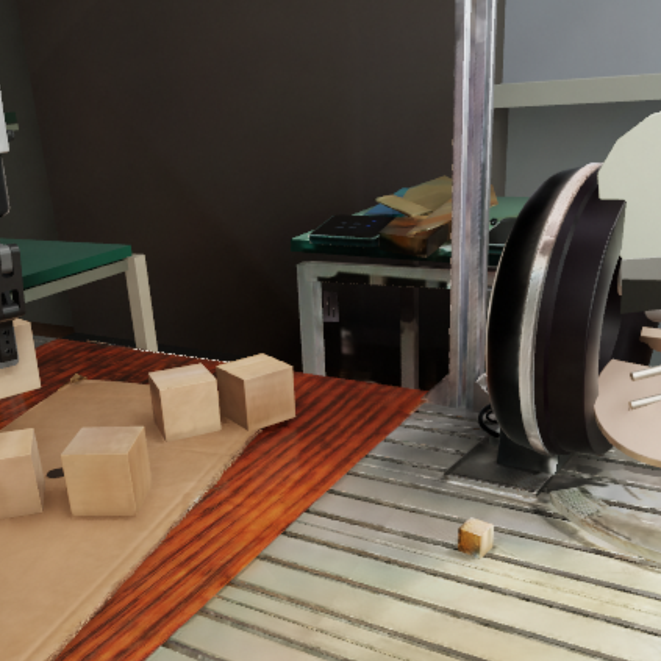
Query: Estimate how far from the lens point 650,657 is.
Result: 20.1 inches
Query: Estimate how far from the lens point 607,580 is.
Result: 23.2 inches
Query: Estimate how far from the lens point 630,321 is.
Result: 30.7 inches
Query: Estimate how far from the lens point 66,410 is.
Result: 36.1 inches
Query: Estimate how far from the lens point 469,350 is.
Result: 34.5 inches
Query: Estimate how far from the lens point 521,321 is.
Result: 25.0 inches
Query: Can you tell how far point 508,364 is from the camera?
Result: 25.5 inches
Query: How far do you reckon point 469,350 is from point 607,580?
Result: 13.1 inches
